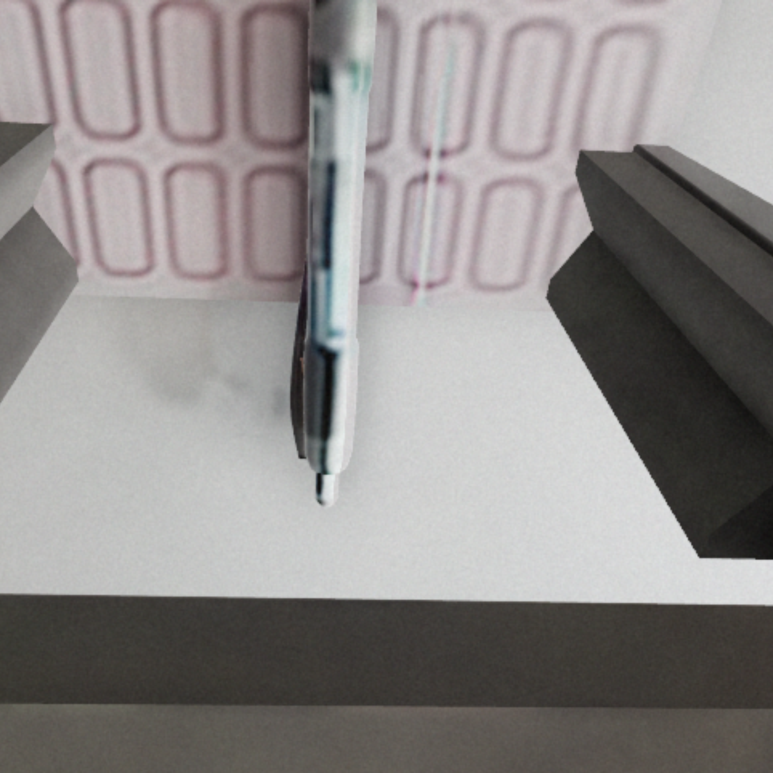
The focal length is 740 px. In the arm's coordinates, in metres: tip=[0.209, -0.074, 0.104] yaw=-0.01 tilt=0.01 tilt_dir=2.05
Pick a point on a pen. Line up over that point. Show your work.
Pen: pixel (355, 34)
Where the gripper would land: (319, 169)
Gap right in the picture ≈ 0.005 m
Gap up in the picture ≈ 0.019 m
Picture right, in the arm's axes = (cos(yaw), sin(yaw)) = (cos(-0.01), sin(-0.01)) = (1.000, -0.010)
Picture up, in the arm's axes = (-sin(yaw), cos(yaw)) = (0.010, 1.000)
Move = gap right × picture right + gap up × picture up = 0.005 × (1.000, -0.010) + 0.019 × (0.010, 1.000) = (0.005, 0.019) m
Goal = tip + move = (0.209, -0.074) + (0.005, 0.019) = (0.214, -0.055) m
Length of the move = √(0.005² + 0.019²) = 0.01965 m
Lined up to begin with (within 0.02 m)? 0.01965 < 0.02, so yes
